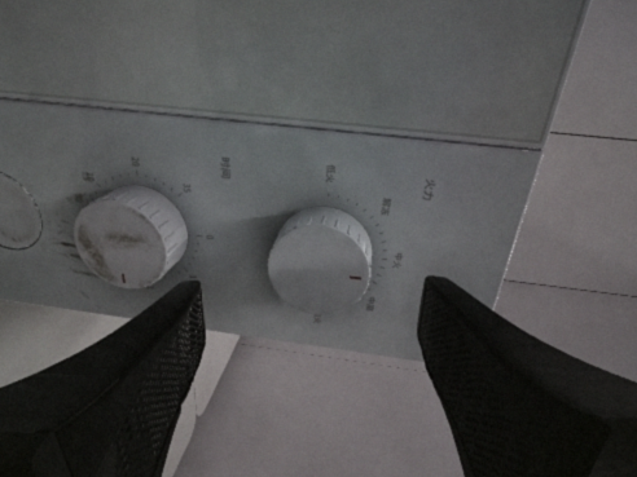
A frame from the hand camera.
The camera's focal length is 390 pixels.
(1) Depth estimate for point (241, 348), please.
Solution: ~0.749m
(2) how far past point (442, 305) is point (320, 213), depth-wise
Solution: ~0.036m
(3) What's the camera-distance offset of point (33, 133) beyond point (240, 63)?
Solution: ~0.020m
(4) How far is point (442, 305) away from point (33, 133)?
Solution: ~0.163m
(5) Please report the distance between the lens and point (424, 193).
Solution: ~0.141m
(6) What is the depth value of point (316, 251)?
Solution: ~0.137m
(7) Give me the direct distance from point (316, 251) to point (320, 213).
Solution: ~0.014m
